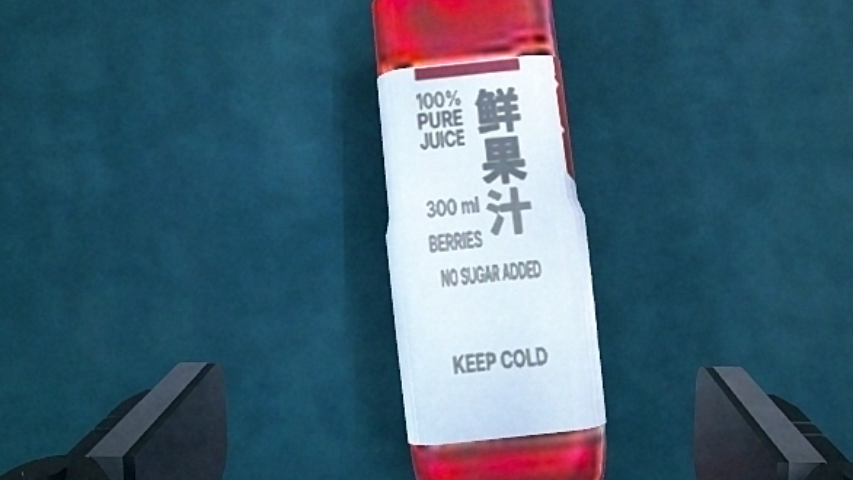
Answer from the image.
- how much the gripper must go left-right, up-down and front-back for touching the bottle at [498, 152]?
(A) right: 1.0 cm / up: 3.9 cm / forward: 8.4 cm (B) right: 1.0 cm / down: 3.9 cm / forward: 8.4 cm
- (A)
